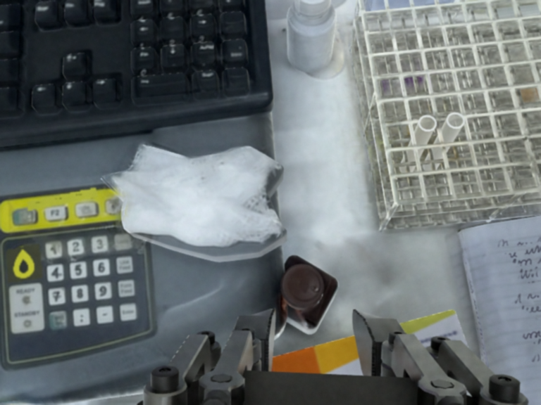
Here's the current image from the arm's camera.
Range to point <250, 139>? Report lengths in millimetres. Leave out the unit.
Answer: 329
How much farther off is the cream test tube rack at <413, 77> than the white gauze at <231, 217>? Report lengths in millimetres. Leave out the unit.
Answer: 104
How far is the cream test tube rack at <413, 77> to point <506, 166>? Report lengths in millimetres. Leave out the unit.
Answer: 102
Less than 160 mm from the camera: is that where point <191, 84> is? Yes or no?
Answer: no
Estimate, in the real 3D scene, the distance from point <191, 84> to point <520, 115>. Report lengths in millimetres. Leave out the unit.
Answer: 220
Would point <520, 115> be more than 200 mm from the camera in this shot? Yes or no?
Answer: yes
